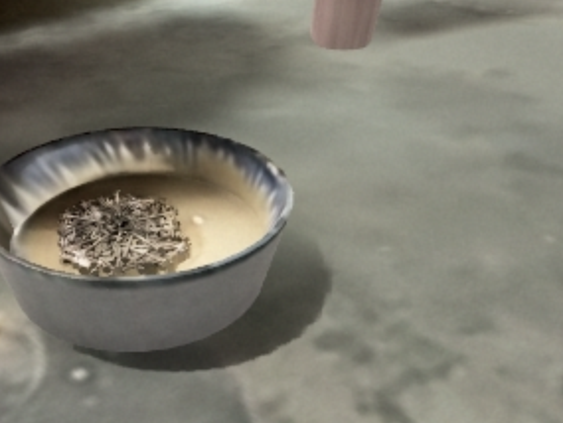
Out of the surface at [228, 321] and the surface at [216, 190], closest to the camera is the surface at [228, 321].
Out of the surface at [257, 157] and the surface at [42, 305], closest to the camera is the surface at [42, 305].
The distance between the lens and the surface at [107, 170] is 25.0 centimeters.
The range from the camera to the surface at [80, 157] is 24.4 centimeters.
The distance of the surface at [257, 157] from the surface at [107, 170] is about 5.9 centimeters.
